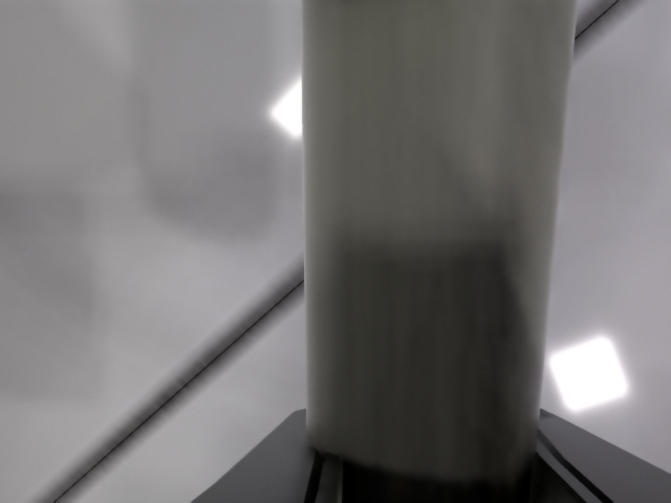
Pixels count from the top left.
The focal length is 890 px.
Tell me which of point x=21, y=361 and point x=51, y=69 is more distant from the lens.
[a] point x=51, y=69
[b] point x=21, y=361
[b] point x=21, y=361

Where along the depth axis is point x=155, y=105, counting from the camera?
[a] 8.2 cm
[b] 13.6 cm
[b] 13.6 cm

How far away does point x=645, y=99 sit from the point where this was shot?
[a] 3.4 cm
[b] 6.8 cm
[c] 13.5 cm
[c] 13.5 cm

distance camera point x=610, y=155
[a] 24.8 cm
[b] 44.3 cm
[c] 7.8 cm
[d] 13.9 cm
[d] 13.9 cm

Tell me if point x=233, y=278 is beyond 7.3 cm from the camera.
[a] No
[b] Yes
[b] Yes

